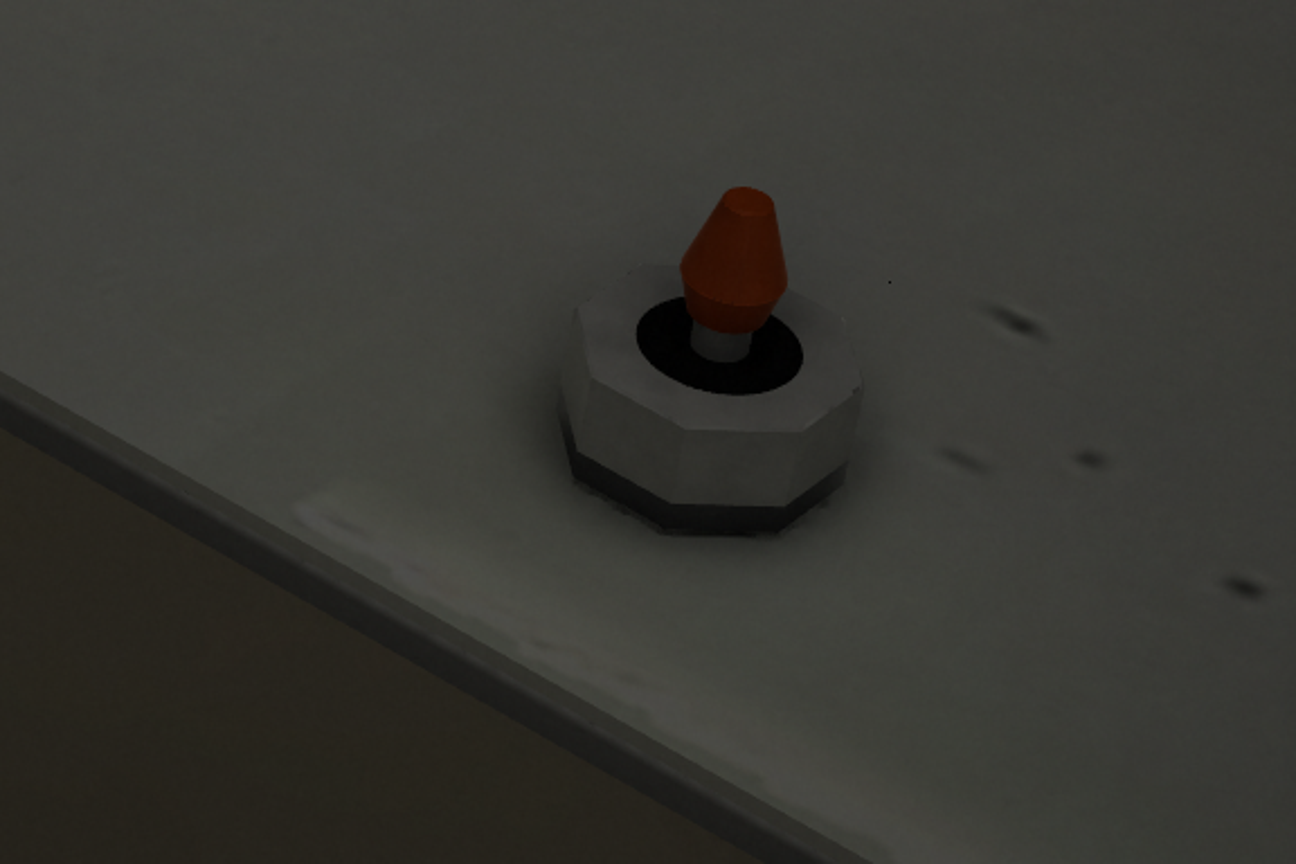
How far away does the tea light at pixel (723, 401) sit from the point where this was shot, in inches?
About 22.2 inches.
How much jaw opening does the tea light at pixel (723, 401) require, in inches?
About 1.2 inches.
